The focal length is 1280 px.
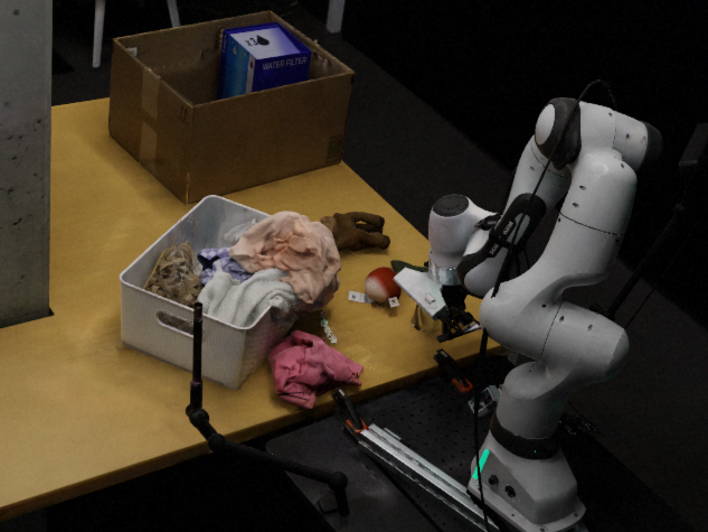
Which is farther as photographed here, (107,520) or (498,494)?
(107,520)

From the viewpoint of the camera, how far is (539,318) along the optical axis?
208.9cm

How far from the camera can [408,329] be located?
275.2cm

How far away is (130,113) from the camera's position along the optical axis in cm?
309.0

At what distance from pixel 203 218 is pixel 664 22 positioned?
198.0 centimetres

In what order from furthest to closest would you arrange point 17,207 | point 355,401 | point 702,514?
1. point 702,514
2. point 355,401
3. point 17,207

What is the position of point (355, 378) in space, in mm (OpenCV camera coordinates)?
(2, 222, 2547)

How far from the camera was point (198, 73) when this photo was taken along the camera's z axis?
3283 millimetres

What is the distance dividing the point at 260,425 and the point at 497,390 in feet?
1.570

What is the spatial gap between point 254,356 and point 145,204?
2.092ft

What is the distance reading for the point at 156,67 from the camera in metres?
3.185

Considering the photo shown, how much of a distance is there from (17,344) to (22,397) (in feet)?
0.508

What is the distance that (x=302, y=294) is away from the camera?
8.246 feet

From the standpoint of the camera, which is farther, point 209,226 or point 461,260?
point 209,226

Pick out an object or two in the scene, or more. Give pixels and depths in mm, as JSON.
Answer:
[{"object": "brown cardboard box", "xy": [151, 118], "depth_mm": 3017}, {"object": "light pink cloth", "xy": [264, 251], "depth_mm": 2570}, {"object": "brown moose", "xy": [347, 227], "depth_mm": 2922}]

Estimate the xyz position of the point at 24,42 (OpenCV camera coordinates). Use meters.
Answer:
(-0.572, -0.388, 2.229)

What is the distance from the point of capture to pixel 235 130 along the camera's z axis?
9.752ft

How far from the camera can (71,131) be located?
319.9cm
